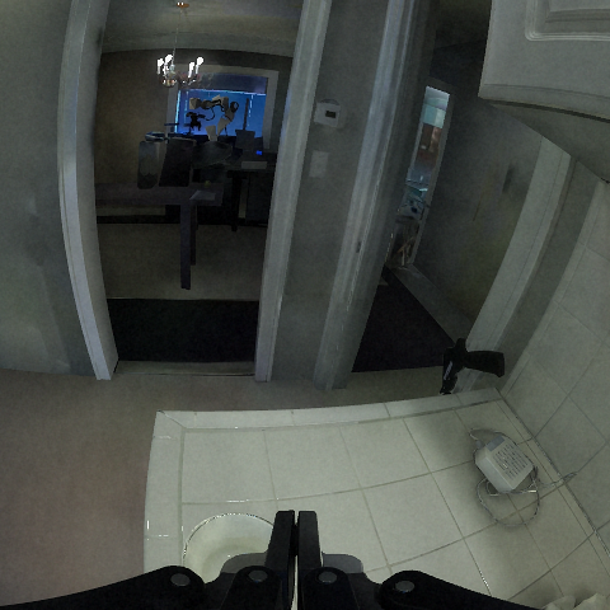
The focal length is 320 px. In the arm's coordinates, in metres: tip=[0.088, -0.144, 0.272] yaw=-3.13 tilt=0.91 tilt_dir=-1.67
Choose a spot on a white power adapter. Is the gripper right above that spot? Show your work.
White power adapter: at (510, 474)
Where the gripper would land: (265, 600)
Gap right in the image ≈ 0.334 m
Gap up in the image ≈ 0.140 m
Image right, in the arm's axes = (cos(yaw), sin(yaw)) = (cos(-3.13), sin(-3.13)) = (-1.000, -0.012)
Image up, in the arm's axes = (-sin(yaw), cos(yaw)) = (0.012, -1.000)
Move = gap right × image right + gap up × image up = 0.334 × (-1.000, -0.012) + 0.140 × (0.012, -1.000) = (-0.332, -0.144) m
New position = tip + move = (0.088, -0.144) + (-0.332, -0.144) = (-0.244, -0.288) m
Distance to move = √((-0.332)² + (-0.144)²) = 0.362 m
Lined up (within 0.02 m)? 0.362 ≥ 0.02, so no
